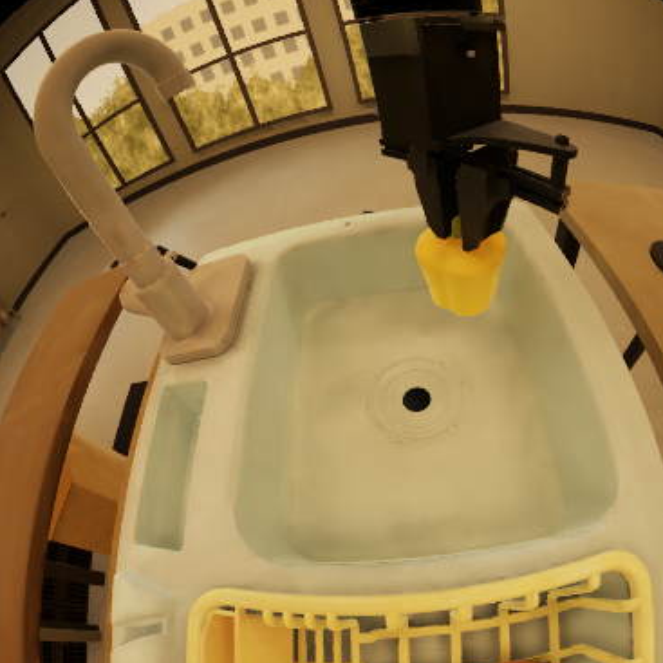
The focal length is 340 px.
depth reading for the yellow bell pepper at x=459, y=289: 17 cm
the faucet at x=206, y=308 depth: 20 cm
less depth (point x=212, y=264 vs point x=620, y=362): Point x=620, y=362
